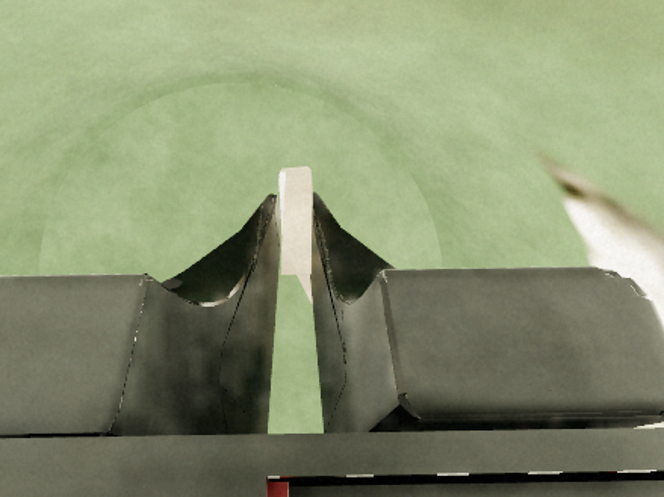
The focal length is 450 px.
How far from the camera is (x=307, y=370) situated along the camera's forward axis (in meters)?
0.20

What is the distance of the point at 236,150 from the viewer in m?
0.18

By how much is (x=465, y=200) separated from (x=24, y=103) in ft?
0.46

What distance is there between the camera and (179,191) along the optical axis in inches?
7.02

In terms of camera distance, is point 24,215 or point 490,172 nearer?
point 490,172

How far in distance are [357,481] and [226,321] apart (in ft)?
0.13

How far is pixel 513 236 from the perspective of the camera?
0.477 ft

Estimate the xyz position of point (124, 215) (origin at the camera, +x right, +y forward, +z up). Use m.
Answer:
(-0.084, 0.178, 0.014)

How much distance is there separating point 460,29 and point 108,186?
0.15 metres

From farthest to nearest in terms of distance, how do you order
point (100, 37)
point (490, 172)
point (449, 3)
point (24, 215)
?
point (24, 215) → point (490, 172) → point (100, 37) → point (449, 3)

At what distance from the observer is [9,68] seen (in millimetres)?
101

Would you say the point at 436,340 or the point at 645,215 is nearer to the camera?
the point at 436,340

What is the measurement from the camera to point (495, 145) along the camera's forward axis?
0.12 meters

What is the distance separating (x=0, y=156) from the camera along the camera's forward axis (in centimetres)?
13.4

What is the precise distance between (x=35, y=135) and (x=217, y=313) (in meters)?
0.12

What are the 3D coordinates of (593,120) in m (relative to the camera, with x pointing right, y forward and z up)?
(0.048, 0.086, 0.024)

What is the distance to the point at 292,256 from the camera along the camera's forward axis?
0.10m

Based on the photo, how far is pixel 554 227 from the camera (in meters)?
0.12

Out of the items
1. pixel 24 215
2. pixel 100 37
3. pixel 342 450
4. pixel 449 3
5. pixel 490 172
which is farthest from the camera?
pixel 24 215

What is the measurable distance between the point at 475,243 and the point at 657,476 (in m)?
0.14

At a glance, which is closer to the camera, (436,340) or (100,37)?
(436,340)

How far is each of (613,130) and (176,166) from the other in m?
0.15

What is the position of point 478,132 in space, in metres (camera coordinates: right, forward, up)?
(0.039, 0.123, 0.031)
